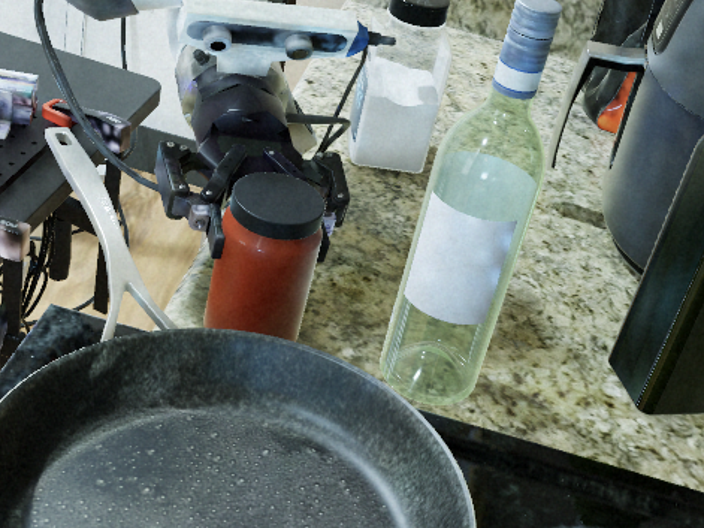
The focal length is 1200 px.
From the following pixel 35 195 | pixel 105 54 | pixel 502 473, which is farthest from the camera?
pixel 105 54

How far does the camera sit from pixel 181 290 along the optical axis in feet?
3.135

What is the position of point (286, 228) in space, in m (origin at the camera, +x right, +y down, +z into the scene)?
(-0.045, -0.024, 0.817)

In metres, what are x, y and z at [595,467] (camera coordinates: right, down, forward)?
(0.160, 0.134, 0.788)

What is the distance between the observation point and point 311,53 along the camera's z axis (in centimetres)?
92.0

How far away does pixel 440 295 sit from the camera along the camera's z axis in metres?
0.838

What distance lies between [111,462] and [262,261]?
0.193 meters

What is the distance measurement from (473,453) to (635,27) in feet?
2.335

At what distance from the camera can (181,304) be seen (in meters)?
0.936

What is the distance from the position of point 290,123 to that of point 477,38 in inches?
22.60

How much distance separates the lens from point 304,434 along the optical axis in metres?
0.745

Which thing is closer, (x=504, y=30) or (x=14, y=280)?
(x=14, y=280)

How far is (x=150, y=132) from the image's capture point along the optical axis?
2779 millimetres

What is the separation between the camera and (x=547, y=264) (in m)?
1.091

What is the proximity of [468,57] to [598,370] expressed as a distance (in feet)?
1.883

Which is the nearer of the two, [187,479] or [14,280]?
[187,479]

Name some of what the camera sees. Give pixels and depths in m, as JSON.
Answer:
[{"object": "white container", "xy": [393, 133], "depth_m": 1.148}, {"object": "clear bottle", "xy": [470, 193], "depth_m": 0.791}, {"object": "black frying pan", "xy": [124, 480], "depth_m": 0.686}]

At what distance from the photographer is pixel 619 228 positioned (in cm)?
109.4
